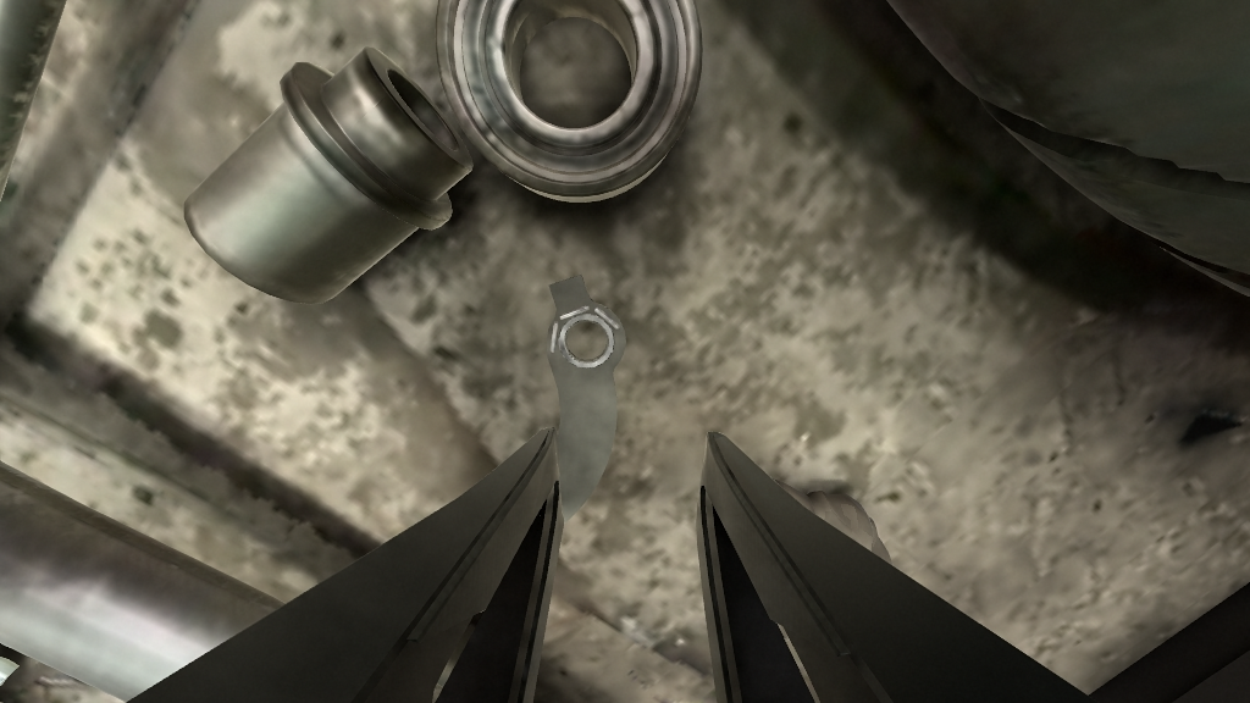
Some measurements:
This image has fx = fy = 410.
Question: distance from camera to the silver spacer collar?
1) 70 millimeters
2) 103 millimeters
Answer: 1)

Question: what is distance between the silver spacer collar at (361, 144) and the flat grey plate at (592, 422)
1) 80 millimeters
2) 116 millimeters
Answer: 1)

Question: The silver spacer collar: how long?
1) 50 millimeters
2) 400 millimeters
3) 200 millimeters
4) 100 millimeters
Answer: 1)

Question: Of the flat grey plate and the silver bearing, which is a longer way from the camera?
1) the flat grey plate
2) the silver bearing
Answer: 1)

